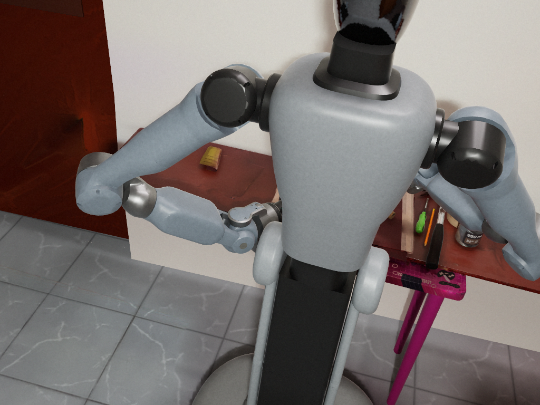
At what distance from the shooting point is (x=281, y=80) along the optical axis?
0.91 meters

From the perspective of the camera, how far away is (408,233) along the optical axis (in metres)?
1.53

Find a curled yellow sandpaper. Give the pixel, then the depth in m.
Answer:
[211,152], 1.721 m

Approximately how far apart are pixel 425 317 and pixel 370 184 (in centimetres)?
79.8

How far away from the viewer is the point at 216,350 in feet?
6.60

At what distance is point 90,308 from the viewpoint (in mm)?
2108

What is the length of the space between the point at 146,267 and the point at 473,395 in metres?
1.32

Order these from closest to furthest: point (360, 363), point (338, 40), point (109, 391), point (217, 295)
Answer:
point (338, 40) → point (109, 391) → point (360, 363) → point (217, 295)

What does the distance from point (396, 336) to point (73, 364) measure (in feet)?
3.83

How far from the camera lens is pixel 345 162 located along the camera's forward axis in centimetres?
88.8

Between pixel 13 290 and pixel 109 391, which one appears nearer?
pixel 109 391

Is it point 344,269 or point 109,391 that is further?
point 109,391

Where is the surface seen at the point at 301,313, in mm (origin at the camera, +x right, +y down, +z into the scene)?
(67, 236, 1197)

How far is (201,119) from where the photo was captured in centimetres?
98.1

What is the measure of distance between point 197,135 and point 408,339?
1433 millimetres

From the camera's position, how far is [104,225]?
237.2 cm

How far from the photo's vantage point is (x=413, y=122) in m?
0.84

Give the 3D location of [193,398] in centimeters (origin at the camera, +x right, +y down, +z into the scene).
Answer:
(-25.5, 65.1, 186.9)
